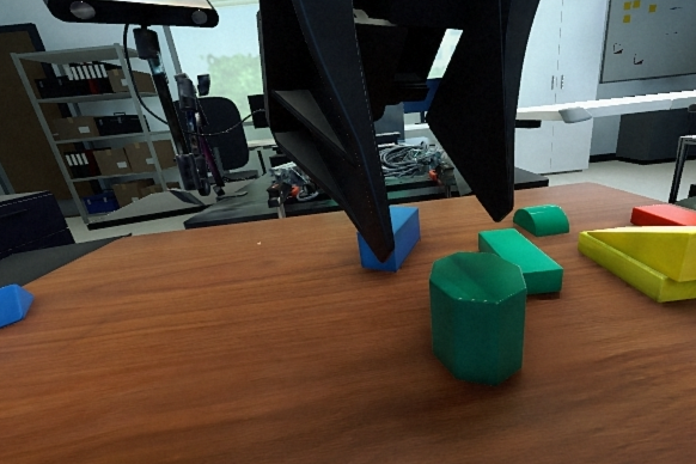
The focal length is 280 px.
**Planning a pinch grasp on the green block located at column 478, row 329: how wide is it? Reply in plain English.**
A grasp on the green block located at column 478, row 329 requires a jaw opening of about 0.037 m.

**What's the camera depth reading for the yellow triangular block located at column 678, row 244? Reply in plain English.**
The yellow triangular block located at column 678, row 244 has a depth from the camera of 0.134 m.

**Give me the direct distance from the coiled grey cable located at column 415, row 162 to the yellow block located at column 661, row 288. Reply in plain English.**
The distance of the coiled grey cable located at column 415, row 162 from the yellow block located at column 661, row 288 is about 0.407 m.

